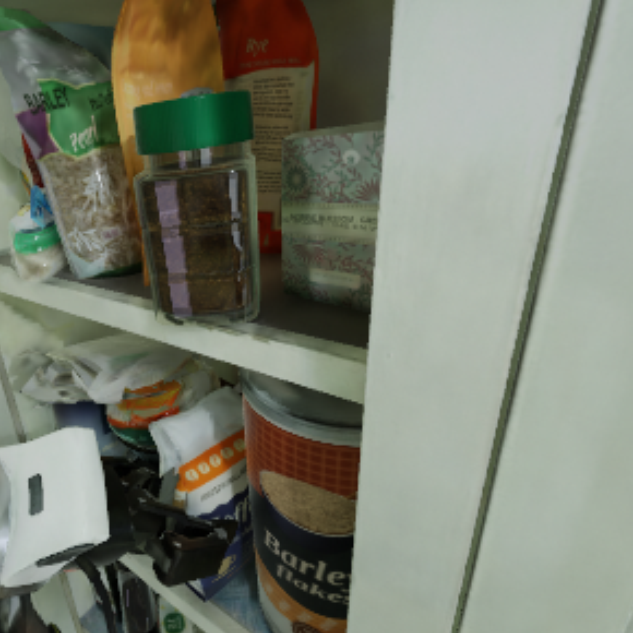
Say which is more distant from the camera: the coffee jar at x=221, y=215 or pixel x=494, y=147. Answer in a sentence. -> The coffee jar at x=221, y=215 is further.
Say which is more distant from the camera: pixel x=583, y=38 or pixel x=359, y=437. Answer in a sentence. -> Pixel x=359, y=437 is further.
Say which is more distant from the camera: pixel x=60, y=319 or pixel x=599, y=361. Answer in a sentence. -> Pixel x=60, y=319 is further.
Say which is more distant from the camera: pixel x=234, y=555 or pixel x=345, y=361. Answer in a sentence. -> Pixel x=234, y=555 is further.
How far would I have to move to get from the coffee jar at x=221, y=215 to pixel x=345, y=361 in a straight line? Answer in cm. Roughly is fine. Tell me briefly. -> Estimated: 9 centimetres.
